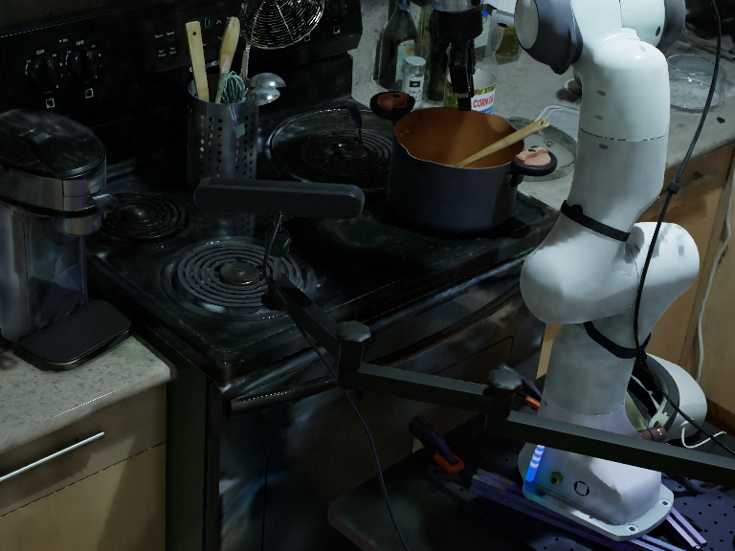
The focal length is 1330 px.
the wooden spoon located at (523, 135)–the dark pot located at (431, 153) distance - 0.19 m
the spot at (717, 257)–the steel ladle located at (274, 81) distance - 1.30 m
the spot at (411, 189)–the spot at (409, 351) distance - 0.30 m
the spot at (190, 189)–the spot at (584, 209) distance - 0.88 m
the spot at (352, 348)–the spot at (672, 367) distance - 0.90 m
